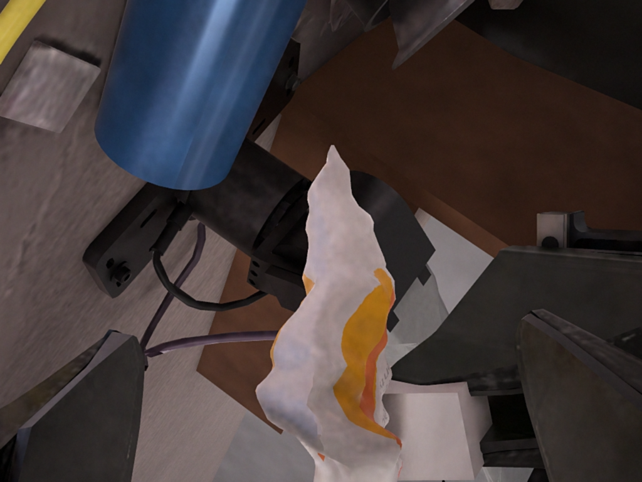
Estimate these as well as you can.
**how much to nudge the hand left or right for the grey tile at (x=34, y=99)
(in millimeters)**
Left: 103 mm

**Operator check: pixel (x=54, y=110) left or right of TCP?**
Left

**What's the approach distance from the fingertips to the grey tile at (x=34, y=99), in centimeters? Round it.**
15 cm

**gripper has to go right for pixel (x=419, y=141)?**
Yes

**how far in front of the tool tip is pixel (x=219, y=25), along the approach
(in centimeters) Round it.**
15 cm

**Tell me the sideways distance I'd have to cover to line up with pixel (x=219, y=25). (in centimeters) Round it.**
Left: 3 cm

